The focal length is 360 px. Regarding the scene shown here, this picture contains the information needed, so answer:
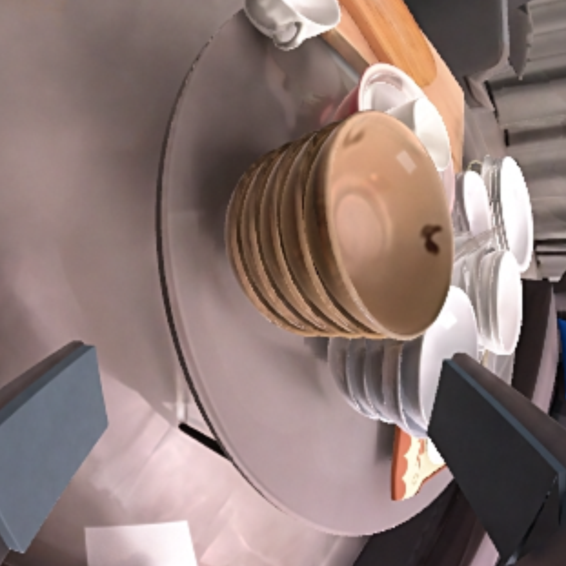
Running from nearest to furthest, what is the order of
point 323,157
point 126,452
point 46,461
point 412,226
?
point 46,461 → point 323,157 → point 412,226 → point 126,452

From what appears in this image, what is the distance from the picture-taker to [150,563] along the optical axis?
0.579m

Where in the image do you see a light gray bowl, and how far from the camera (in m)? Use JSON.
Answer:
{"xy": [372, 346], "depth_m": 0.248}

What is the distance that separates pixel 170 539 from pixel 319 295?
0.755m

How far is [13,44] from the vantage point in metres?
0.471

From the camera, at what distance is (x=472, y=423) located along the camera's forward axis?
5.8cm

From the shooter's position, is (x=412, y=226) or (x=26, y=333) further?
(x=26, y=333)

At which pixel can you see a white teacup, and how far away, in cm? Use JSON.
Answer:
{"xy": [299, 4], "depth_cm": 30.6}

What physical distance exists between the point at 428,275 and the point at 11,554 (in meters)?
0.810

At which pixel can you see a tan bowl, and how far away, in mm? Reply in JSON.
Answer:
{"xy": [377, 195], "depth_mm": 231}

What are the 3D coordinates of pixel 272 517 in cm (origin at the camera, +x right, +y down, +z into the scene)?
(-2.8, 61.0, 80.2)

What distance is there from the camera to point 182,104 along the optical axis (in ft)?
0.798

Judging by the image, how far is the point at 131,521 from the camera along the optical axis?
1.883 feet

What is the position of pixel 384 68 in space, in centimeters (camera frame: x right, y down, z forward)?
(9.7, -21.2, 30.2)

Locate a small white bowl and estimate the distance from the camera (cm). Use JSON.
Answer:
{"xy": [510, 275], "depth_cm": 36.6}

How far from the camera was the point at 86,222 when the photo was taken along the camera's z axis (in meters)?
0.583

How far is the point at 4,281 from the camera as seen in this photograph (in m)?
0.482

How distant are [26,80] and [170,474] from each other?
84.7 centimetres

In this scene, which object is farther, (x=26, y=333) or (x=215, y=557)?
(x=215, y=557)

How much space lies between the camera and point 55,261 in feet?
1.785

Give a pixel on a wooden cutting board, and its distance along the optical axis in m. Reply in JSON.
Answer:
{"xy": [406, 42], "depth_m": 0.404}

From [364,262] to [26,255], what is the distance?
0.568 meters
